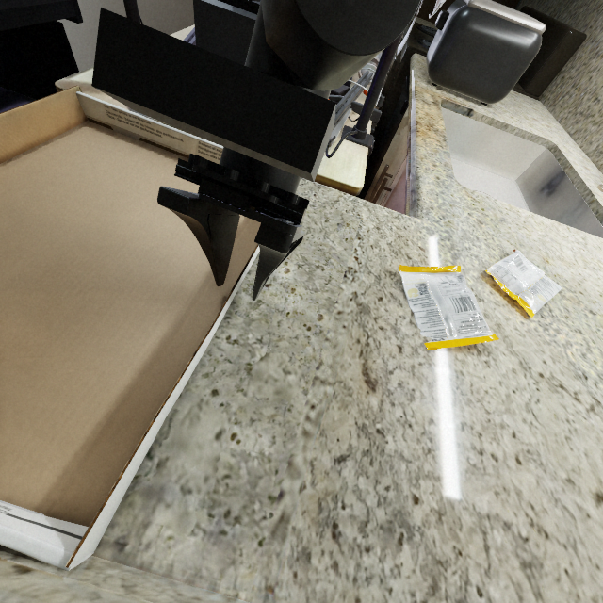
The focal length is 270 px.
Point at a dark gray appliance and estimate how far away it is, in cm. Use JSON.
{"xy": [505, 36], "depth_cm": 80.4}
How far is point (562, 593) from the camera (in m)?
0.21
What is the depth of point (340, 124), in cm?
76.3
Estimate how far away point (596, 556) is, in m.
0.23
